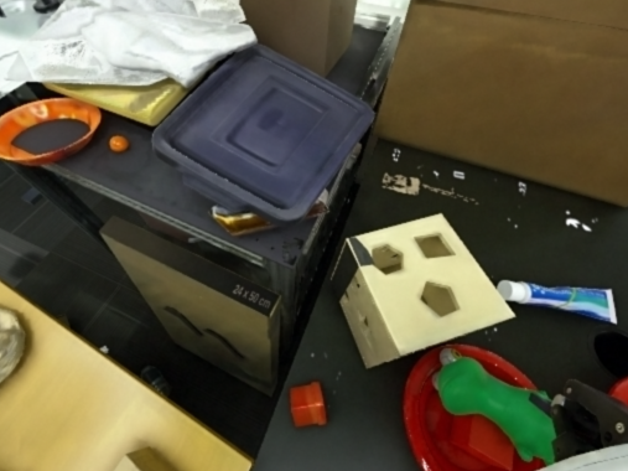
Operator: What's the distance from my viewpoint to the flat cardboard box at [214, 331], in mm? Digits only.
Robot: 716
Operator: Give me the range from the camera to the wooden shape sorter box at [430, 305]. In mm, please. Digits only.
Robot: 462
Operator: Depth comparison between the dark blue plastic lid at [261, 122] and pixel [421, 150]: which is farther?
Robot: pixel [421, 150]
